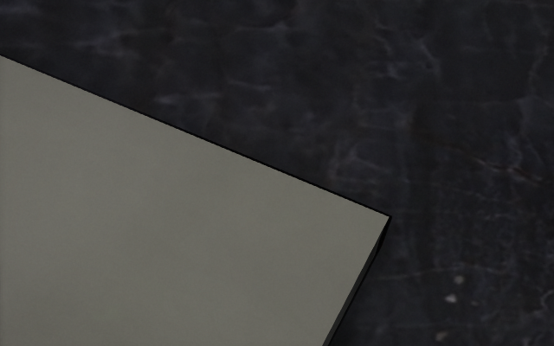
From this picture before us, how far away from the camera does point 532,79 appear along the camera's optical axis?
0.572m

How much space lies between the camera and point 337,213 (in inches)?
19.38

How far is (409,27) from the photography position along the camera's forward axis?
58.0cm

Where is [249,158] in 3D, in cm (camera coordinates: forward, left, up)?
(50.0, 0.7, 0.4)

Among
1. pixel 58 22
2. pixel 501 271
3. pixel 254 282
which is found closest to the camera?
pixel 254 282

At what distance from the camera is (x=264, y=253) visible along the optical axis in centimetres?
48.7

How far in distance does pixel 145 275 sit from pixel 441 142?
11.2 cm

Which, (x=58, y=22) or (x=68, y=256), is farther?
(x=58, y=22)

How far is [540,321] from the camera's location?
512mm

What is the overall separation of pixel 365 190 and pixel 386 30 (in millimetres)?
66

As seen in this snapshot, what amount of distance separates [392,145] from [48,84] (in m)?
0.105

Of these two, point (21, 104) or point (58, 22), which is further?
point (58, 22)

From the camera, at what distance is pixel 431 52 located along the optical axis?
0.574 m

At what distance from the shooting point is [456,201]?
536 mm

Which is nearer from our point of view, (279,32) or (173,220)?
(173,220)

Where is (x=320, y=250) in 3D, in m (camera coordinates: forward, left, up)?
(0.488, -0.011, -0.020)

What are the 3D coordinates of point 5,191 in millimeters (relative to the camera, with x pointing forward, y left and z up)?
(495, 72, -5)

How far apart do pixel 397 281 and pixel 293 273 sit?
4.2 centimetres

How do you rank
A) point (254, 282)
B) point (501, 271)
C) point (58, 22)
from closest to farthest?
point (254, 282), point (501, 271), point (58, 22)

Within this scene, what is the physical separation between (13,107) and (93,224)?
42 millimetres

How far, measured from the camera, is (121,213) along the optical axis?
49.3cm

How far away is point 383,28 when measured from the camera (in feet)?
1.897

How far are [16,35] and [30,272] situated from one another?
0.332 feet
